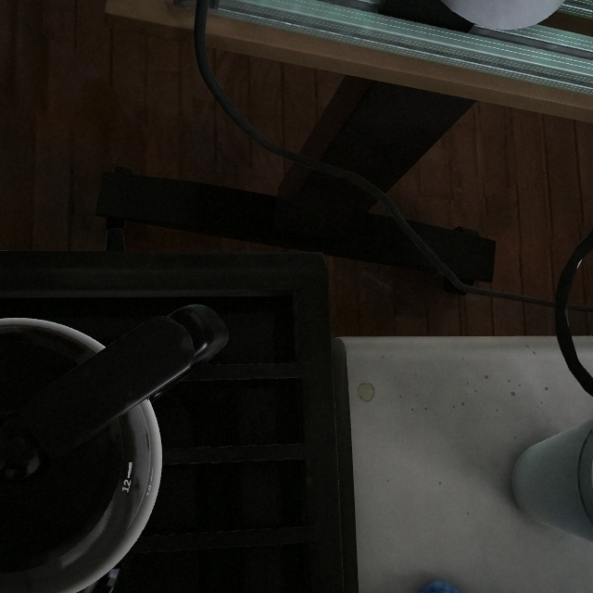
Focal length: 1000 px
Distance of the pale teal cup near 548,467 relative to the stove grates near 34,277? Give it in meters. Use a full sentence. Going straight from the stove grates near 34,277 to the pale teal cup near 548,467 covers 0.34 m.
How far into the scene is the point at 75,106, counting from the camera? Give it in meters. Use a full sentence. The distance from the camera to the point at 75,106 is 1.65 m.
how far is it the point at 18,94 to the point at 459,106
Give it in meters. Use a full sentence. The distance separating the point at 18,94 and the point at 459,106 is roughly 0.91 m.
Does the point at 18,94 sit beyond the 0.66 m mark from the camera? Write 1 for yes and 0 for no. 1
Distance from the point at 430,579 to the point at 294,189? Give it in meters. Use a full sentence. The distance of the point at 294,189 from the point at 430,579 is about 0.76 m.
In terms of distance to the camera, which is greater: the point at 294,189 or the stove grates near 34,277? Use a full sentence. Of the point at 294,189 and the stove grates near 34,277, the one farther from the camera is the point at 294,189.
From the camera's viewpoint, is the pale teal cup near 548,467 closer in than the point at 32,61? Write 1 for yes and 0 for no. 1
